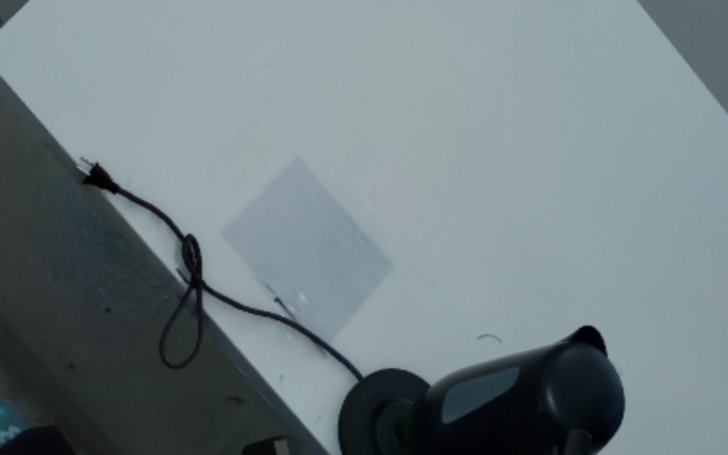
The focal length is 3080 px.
Work out how far the black power cord at 100,172 is from the camera's viewpoint. Tell me briefly. -> 10.7ft or so.
Is pixel 277,443 more remote from the camera than pixel 597,29? (Y/N) -> N
how far apart the black power cord at 100,172 and pixel 431,439
Tell me briefly. -> The distance is about 1.5ft.
